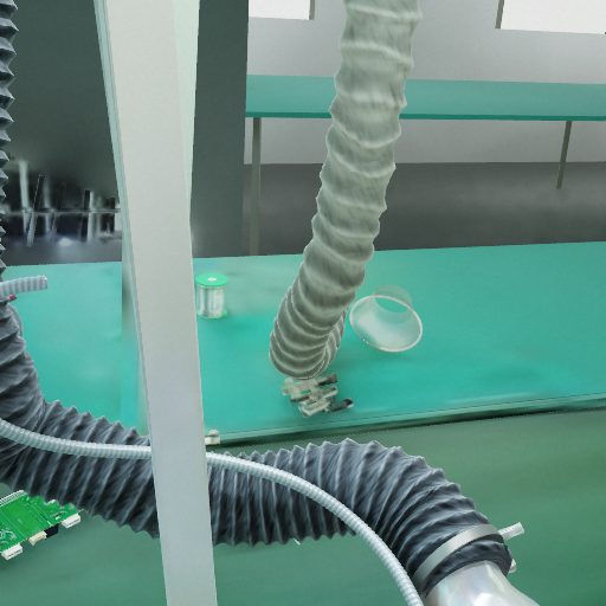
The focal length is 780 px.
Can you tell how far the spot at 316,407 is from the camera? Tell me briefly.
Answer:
The spot at 316,407 sits about 109.6 centimeters away.
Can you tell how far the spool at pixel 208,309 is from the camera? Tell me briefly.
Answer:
The spool at pixel 208,309 sits about 138.0 centimeters away.
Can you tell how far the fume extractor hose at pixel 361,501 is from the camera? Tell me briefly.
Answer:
The fume extractor hose at pixel 361,501 sits about 62.9 centimeters away.
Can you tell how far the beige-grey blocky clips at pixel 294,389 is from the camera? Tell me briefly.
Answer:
The beige-grey blocky clips at pixel 294,389 sits about 112.0 centimeters away.
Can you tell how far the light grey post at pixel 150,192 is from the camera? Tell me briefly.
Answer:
The light grey post at pixel 150,192 sits about 46.5 centimeters away.
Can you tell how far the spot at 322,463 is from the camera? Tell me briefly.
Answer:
The spot at 322,463 sits about 64.5 centimeters away.
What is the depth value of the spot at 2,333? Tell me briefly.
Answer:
Approximately 56.4 centimeters.
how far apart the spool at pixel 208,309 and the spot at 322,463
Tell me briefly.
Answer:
It comes to 76.7 centimeters.
